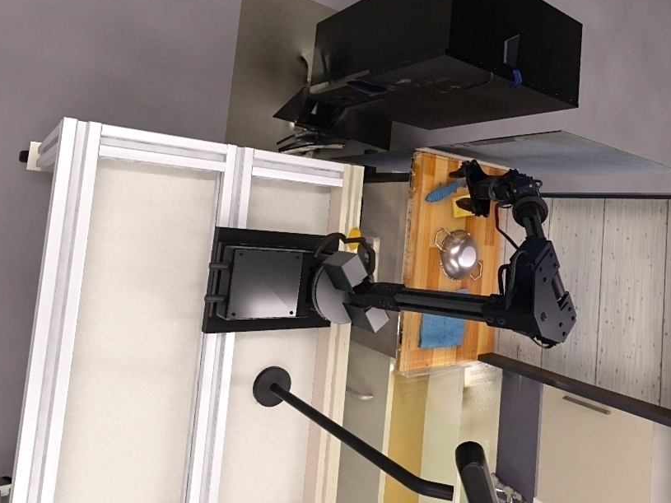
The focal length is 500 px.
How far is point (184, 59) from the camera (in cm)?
113.2
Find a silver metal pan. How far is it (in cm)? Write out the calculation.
Location: (463, 263)
Edges: (452, 231), (464, 277)
Apparent size = sqrt((464 - 452)^2 + (277 - 231)^2) = 48 px
Actual size ≈ 8.9 cm
Distance = focal length * actual size / apparent size = 500 * 8.9 / 48 = 92.7 cm
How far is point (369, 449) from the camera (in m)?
0.563
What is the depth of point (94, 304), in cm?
62.3
